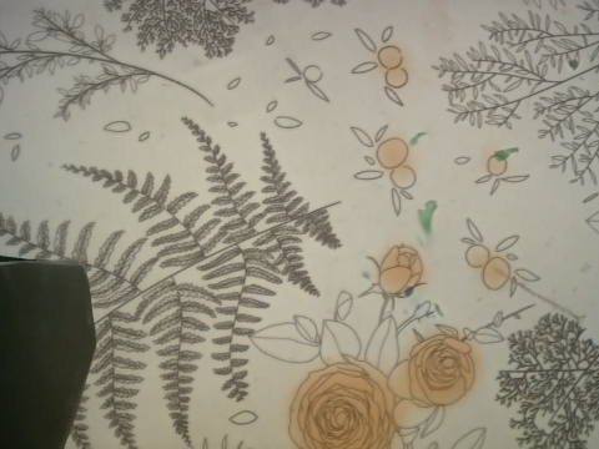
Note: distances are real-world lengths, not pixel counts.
The direct distance between the spot at pixel (x=137, y=20) and the spot at pixel (x=598, y=150) works out to 18.6 cm.
The direct distance between the spot at pixel (x=412, y=87) and the spot at pixel (x=75, y=125) works out to 12.4 cm.
Between the spot at pixel (x=583, y=141) and the spot at pixel (x=378, y=183), the distance is 8.9 cm.
The spot at pixel (x=479, y=144) sits 30.0 cm from the camera.
Comparing how far the spot at pixel (x=75, y=125) and the spot at pixel (x=598, y=150) are from the camera, the farther is the spot at pixel (x=598, y=150).
The spot at pixel (x=378, y=183) has a depth from the camera of 28.9 cm.
The camera sees the spot at pixel (x=137, y=20) at a depth of 27.4 cm.
